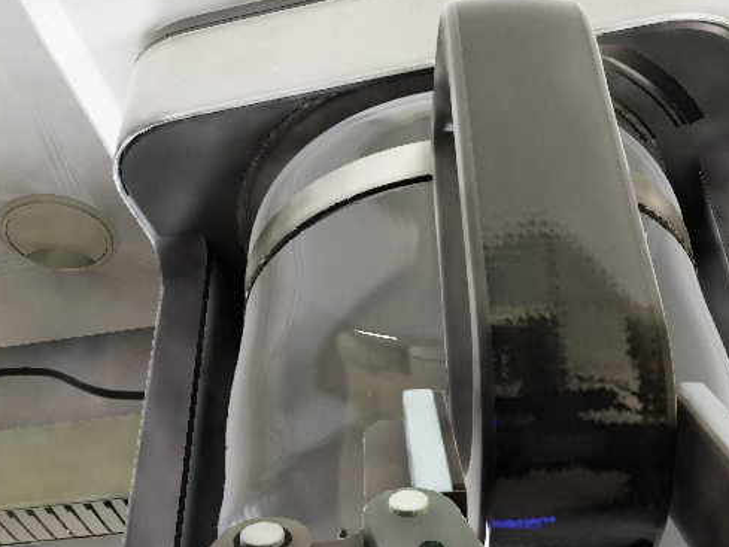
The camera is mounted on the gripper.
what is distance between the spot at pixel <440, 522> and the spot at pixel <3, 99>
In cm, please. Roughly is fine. 46 centimetres
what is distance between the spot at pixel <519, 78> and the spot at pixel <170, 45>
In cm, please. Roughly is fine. 15 centimetres
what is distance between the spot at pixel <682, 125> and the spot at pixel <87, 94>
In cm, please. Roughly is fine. 20 centimetres
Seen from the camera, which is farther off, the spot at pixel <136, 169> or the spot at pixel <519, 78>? the spot at pixel <136, 169>
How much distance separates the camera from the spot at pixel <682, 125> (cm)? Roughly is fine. 29 centimetres
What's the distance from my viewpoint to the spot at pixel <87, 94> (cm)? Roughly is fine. 34 centimetres
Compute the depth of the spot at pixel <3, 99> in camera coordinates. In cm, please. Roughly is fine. 51 centimetres
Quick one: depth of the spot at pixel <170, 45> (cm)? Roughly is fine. 30 centimetres
